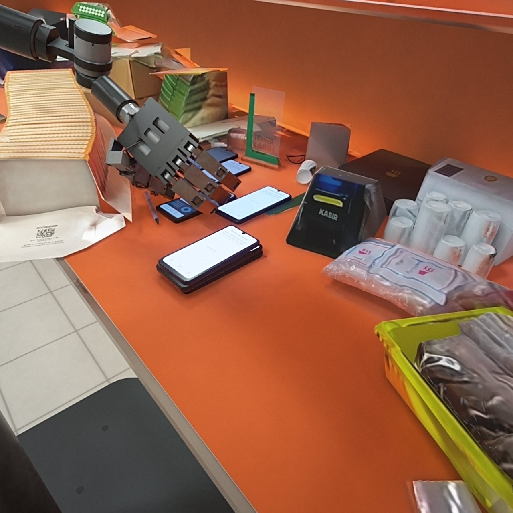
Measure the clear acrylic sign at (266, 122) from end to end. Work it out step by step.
Physical span ~ 18.3 cm
Edges: (260, 166), (271, 89)
Span in pixels = sqrt((271 - 260)**2 + (166 - 89)**2) = 78 px
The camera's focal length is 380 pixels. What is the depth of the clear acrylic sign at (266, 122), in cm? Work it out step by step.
Depth = focal length * physical span / span in pixels = 380 * 18.3 / 78 = 89.2 cm
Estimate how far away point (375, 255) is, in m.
0.613
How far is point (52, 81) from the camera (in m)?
1.054
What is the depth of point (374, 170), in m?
0.914
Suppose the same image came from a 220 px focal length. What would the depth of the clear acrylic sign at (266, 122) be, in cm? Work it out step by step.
Depth = focal length * physical span / span in pixels = 220 * 18.3 / 78 = 51.6 cm
